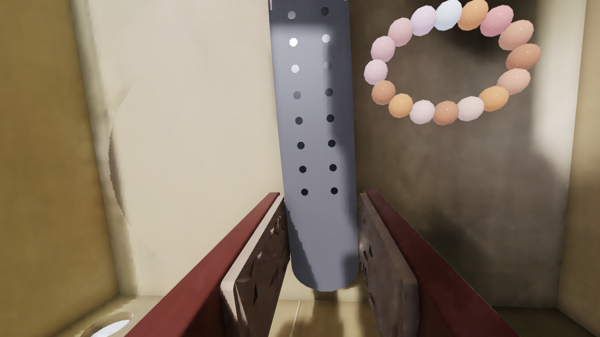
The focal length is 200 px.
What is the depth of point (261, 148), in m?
0.095
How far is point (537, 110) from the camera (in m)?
0.081
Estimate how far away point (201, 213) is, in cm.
10.3
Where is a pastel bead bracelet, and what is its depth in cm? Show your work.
Pixel: (516, 80)
Edge pixels: (436, 10), (470, 120)
Span in the image = sqrt((470 - 436)^2 + (120 - 10)^2) = 115 px
Actual span ≈ 4.2 cm
Distance from the camera = focal length * actual span / span in the image = 200 * 4.2 / 115 = 7.3 cm
